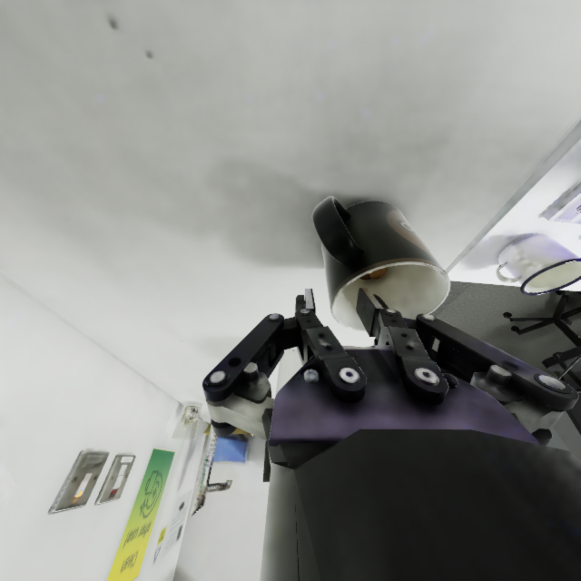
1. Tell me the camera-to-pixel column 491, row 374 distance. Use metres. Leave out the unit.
0.080
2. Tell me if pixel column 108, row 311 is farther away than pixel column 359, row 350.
Yes.
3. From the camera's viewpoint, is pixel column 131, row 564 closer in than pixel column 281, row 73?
No.
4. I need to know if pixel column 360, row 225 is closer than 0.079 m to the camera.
No.
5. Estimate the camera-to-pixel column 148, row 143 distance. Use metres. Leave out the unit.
0.157
